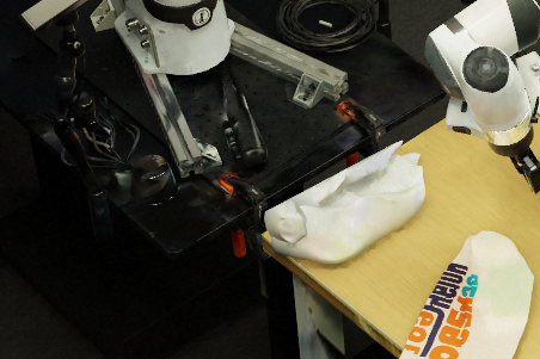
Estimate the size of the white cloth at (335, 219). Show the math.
Physical span: about 28.4 cm
Opposite edges: (277, 251), (422, 174)
Span in pixels = sqrt((422 - 277)^2 + (251 - 174)^2) = 164 px
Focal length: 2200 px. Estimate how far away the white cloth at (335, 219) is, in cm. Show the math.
Distance from the camera = focal length * physical span / span in pixels = 2200 * 28.4 / 164 = 381.0 cm
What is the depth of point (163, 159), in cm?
363.0
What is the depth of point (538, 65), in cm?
336.2
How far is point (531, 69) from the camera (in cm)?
335.8
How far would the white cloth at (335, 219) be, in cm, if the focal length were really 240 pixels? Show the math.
Distance from the camera = focal length * physical span / span in pixels = 240 * 28.4 / 164 = 41.6 cm
